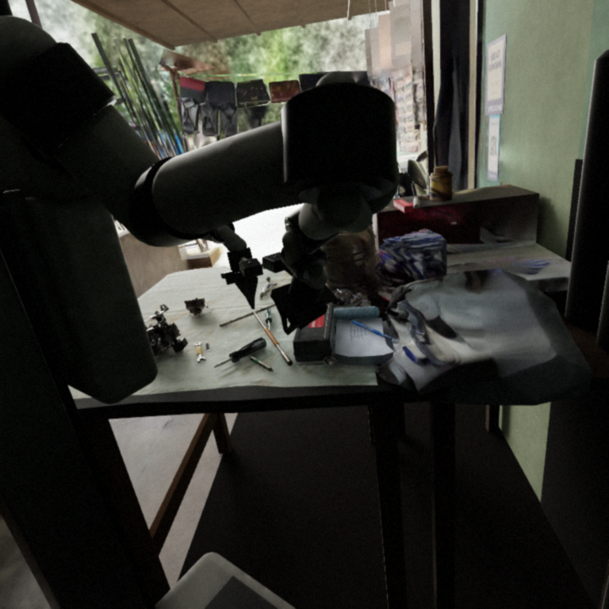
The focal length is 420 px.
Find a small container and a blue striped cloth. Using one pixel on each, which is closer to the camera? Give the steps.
Small container: at (439, 182), depth ≈ 123.8 cm
Blue striped cloth: at (420, 248), depth ≈ 98.7 cm
Depths: 98.7 < 123.8
Answer: blue striped cloth
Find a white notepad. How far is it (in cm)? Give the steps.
Pixel: (366, 352)
Opposite edges: (335, 342), (386, 342)
Apparent size = 386 - 335 = 51 px
True size ≈ 10.6 cm
Distance from the camera = focal length · true size / apparent size = 420 · 10.6 / 51 = 87.3 cm
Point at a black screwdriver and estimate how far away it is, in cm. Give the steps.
Pixel: (256, 343)
Opposite edges: (214, 367), (265, 340)
Apparent size = √((265 - 214)² + (367 - 340)²) = 58 px
True size ≈ 13.0 cm
Distance from the camera = focal length · true size / apparent size = 420 · 13.0 / 58 = 94.1 cm
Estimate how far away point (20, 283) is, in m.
0.505
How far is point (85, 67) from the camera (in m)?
0.402
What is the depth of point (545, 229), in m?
1.205
